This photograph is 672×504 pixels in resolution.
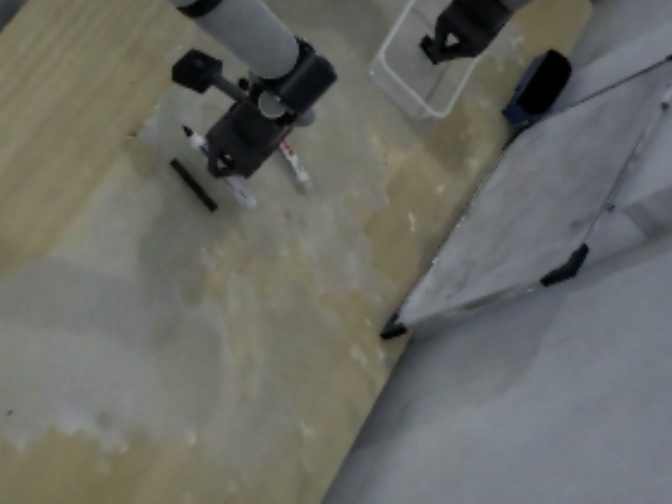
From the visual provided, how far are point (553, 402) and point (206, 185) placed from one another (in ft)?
1.537

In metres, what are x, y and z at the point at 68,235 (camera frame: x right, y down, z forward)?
(-0.285, -0.018, 2.027)

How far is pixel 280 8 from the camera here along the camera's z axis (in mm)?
2320

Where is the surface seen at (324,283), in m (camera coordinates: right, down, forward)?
(-0.014, 0.036, 2.225)

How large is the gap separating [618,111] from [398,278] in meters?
0.328

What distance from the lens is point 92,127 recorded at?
2090 mm

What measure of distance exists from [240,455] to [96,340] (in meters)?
0.206

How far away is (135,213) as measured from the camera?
209.0 cm

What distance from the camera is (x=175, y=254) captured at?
6.912 ft

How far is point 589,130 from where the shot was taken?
7.583 feet

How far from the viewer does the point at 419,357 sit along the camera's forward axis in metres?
2.353

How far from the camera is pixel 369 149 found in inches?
91.96

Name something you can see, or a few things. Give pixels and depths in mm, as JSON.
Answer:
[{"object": "whiteboard eraser", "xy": [529, 101], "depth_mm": 2477}]

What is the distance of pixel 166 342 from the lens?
2062 mm

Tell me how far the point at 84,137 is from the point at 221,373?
0.980ft
